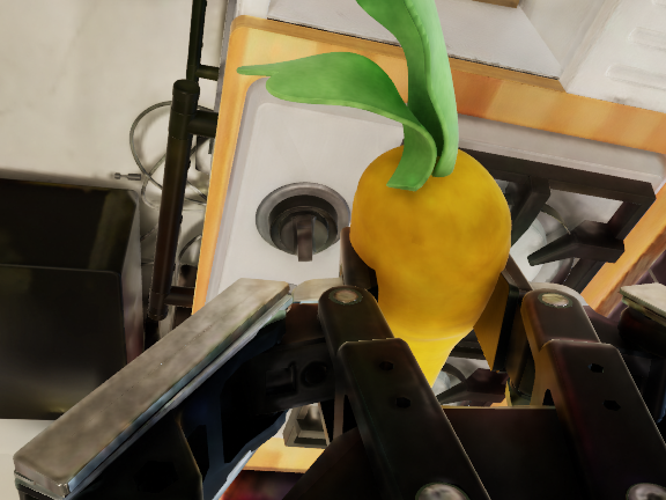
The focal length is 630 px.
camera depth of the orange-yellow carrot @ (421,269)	5.3 in
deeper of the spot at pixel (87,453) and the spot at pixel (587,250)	the spot at pixel (587,250)
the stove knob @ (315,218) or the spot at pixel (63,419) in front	the spot at pixel (63,419)
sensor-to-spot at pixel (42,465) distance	3.1 in
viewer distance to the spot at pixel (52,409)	44.5 in
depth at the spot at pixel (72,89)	35.5 in
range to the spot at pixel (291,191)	12.4 in
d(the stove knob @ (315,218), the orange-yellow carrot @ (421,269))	7.2 in
